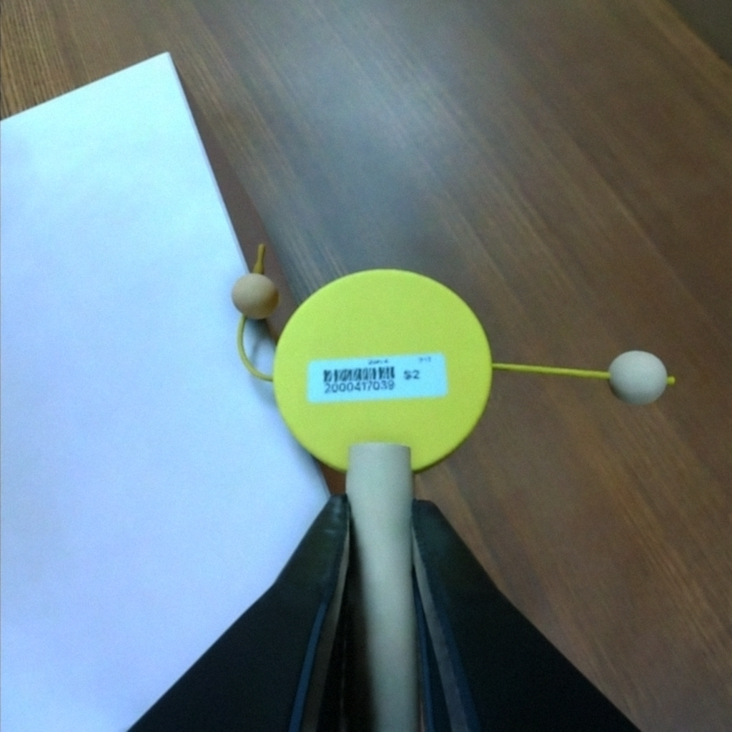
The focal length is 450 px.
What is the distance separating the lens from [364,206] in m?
0.239

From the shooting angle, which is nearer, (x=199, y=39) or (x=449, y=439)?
(x=449, y=439)

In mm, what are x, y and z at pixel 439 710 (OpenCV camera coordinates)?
(12, 55, 73)

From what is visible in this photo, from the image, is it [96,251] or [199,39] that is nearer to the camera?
[96,251]

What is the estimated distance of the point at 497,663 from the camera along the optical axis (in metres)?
0.047

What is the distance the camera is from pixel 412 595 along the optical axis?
86 mm

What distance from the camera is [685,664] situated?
0.166m

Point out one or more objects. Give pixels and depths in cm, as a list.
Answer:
- yellow rattle drum (384, 406): 9.9 cm

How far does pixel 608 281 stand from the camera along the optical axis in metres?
0.212

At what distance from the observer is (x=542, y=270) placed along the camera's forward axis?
0.217m

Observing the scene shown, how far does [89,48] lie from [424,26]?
220 millimetres

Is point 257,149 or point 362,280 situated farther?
point 257,149

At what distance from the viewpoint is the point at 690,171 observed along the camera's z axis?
0.223 m

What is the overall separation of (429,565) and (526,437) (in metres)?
0.143

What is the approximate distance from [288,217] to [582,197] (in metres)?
0.151

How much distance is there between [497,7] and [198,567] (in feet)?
1.080

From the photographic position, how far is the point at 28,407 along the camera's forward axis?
4.76 inches

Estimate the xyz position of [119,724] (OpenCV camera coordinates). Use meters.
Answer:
(-0.053, 0.076, 0.097)
